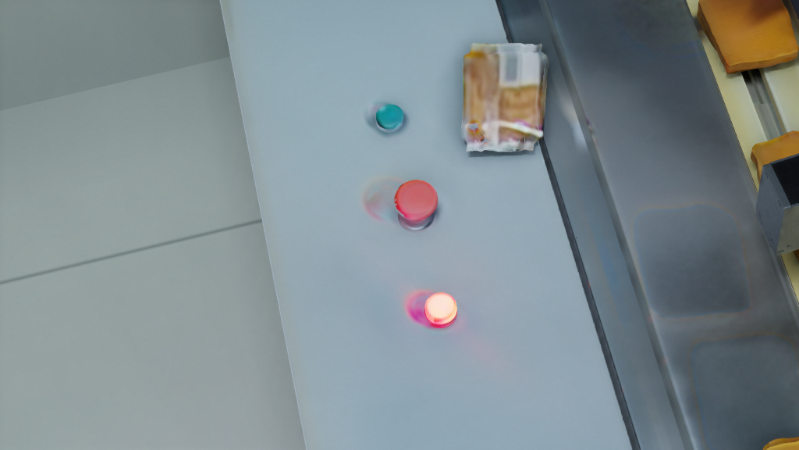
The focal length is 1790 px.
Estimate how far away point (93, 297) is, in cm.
244.8
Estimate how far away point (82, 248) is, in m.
2.488
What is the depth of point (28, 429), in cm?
235.7
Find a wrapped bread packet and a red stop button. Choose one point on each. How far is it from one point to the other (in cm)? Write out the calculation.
Wrapped bread packet: at (508, 103), depth ~ 159.9 cm
Red stop button: at (417, 202), depth ~ 154.5 cm
Gap in the image plane ~ 12.1 cm
Depth gap = 159.9 - 154.5 = 5.4 cm
Distance = sqrt(gap in the image plane**2 + depth gap**2) = sqrt(12.1**2 + 5.4**2) = 13.3 cm
